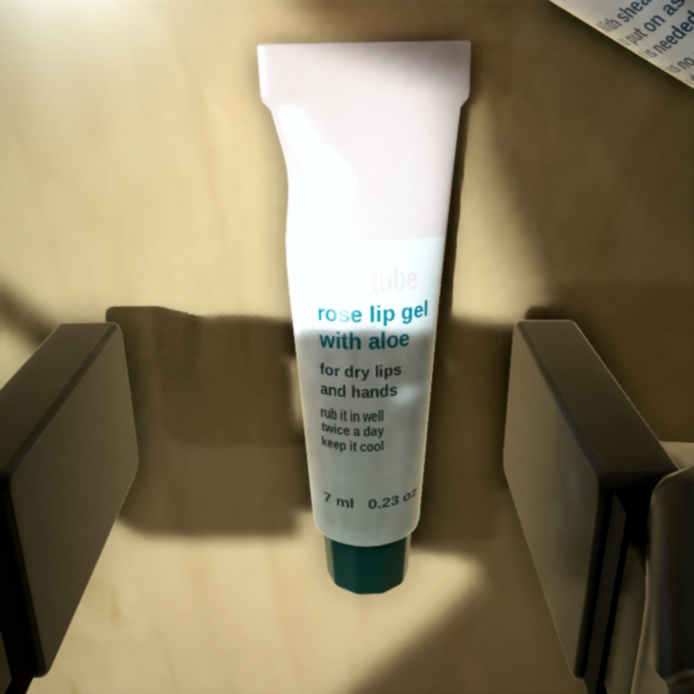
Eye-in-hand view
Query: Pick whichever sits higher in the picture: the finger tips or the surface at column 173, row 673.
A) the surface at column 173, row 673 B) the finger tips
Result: B
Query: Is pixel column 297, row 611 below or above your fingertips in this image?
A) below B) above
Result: A
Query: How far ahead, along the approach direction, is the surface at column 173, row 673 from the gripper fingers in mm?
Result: 5 millimeters
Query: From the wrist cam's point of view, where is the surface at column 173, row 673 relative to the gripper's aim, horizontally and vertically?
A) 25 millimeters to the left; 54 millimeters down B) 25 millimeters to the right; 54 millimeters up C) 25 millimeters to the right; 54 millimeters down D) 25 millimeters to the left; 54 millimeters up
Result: A
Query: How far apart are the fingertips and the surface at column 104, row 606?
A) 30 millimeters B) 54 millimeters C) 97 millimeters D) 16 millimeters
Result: B
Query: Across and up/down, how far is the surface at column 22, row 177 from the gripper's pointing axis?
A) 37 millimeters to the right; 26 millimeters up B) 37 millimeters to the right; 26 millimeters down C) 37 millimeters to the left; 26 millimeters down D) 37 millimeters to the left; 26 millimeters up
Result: D
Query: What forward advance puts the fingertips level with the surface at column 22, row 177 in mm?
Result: 5 millimeters
